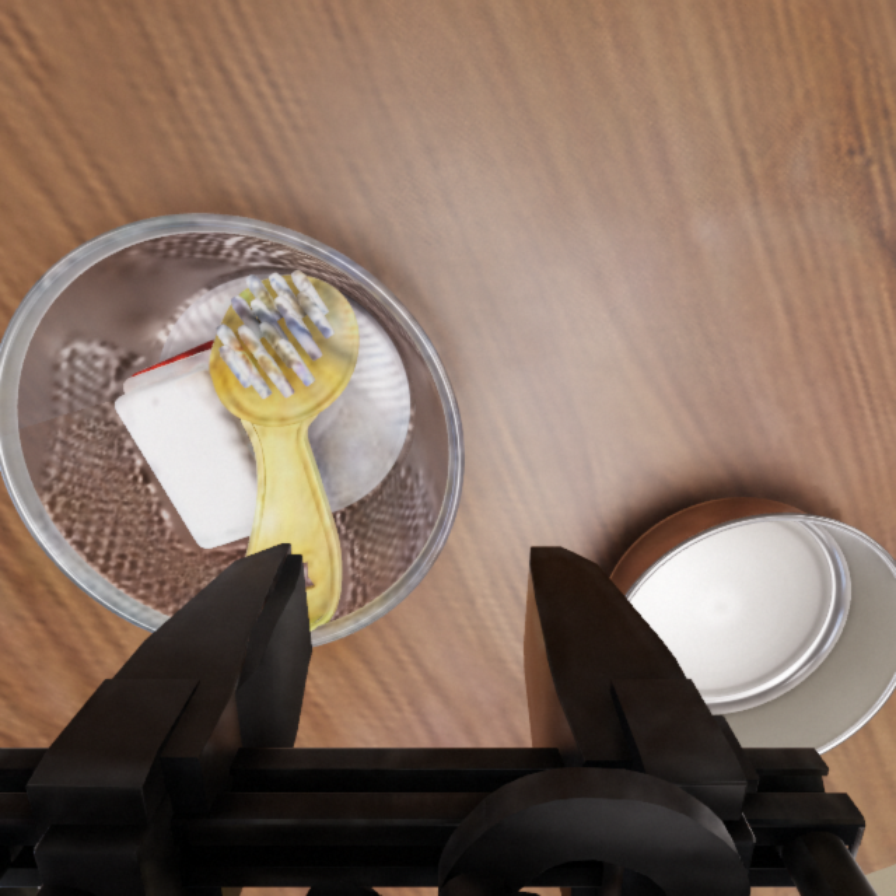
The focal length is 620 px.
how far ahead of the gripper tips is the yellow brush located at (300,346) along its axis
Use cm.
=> The yellow brush located at (300,346) is 8.2 cm ahead.
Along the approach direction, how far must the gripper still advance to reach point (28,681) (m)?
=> 0.096 m or so.
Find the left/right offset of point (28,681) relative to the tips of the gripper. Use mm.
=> Probably 154 mm to the left.
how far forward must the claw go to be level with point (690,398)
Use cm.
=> Around 10.1 cm to go.
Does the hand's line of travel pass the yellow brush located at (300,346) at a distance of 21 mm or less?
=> No.
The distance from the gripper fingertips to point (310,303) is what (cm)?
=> Something like 9.9 cm.
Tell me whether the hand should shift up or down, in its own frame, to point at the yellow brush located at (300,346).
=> To aim directly at the yellow brush located at (300,346), the end effector must shift, in its own frame, up.
